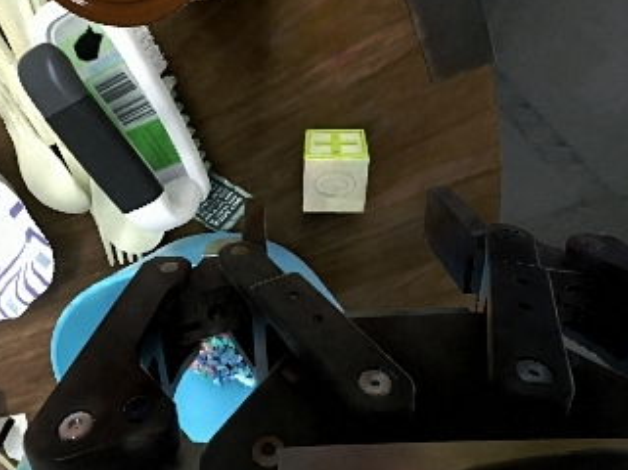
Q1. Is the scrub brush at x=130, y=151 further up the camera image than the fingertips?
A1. yes

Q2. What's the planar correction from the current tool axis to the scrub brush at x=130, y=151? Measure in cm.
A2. 8.0 left and 2.1 up

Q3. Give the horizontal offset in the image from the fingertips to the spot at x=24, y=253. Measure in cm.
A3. 17.5 left

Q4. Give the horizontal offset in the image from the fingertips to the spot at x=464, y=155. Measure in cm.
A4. 7.0 right

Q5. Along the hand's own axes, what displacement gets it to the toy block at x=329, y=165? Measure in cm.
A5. 0.0 left, 0.6 up and 3.4 forward

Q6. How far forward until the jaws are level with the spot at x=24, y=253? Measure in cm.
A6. 8.6

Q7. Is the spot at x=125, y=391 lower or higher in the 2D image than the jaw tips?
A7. lower

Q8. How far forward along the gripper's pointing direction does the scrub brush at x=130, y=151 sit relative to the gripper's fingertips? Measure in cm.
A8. 0.8

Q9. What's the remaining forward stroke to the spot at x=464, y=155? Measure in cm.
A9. 5.5

